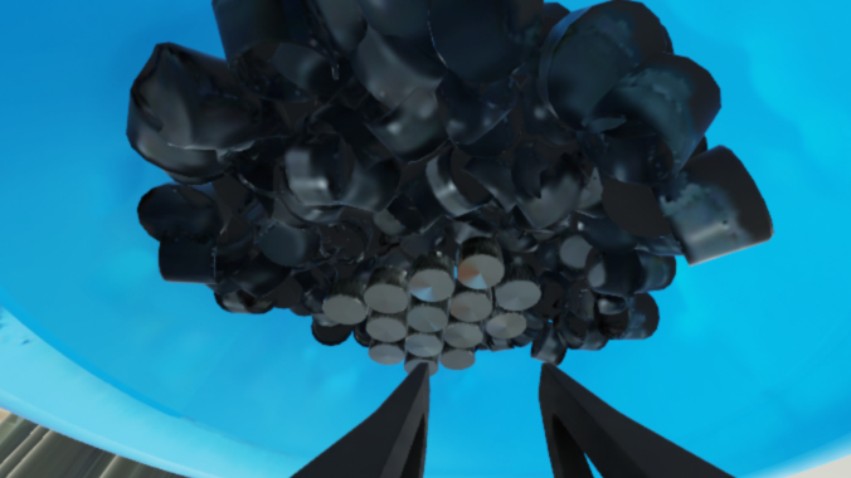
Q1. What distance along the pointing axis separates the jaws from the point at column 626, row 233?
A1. 6.2 cm.

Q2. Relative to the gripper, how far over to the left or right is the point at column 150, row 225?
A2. 14.3 cm left.

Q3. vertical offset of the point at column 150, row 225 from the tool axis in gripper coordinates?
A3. 3.7 cm up.

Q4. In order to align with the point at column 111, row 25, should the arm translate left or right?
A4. Left.

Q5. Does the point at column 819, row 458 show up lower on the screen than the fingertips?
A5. Yes.

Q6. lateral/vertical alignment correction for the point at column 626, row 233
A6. 7.0 cm right / 3.1 cm up.

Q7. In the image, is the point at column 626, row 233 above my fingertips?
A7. Yes.

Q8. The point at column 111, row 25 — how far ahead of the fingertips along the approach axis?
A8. 2.8 cm.

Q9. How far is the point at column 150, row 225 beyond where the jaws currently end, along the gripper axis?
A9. 5.3 cm.

